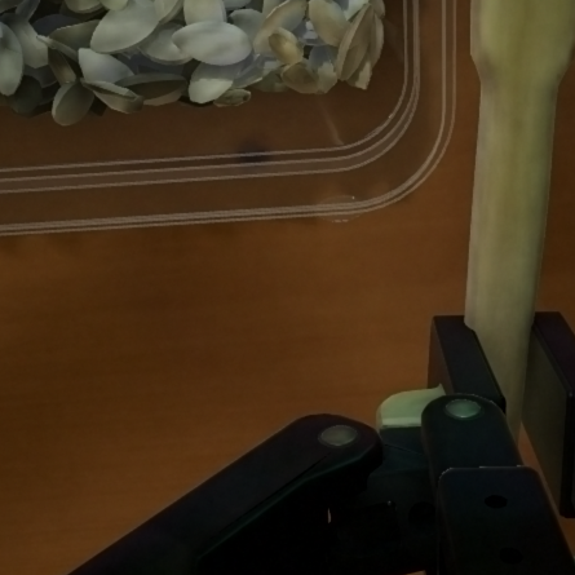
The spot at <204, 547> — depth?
10.1cm

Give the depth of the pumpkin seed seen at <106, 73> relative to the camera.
22.8cm

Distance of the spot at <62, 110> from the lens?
22.6cm

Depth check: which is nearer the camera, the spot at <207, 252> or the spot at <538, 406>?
the spot at <538, 406>

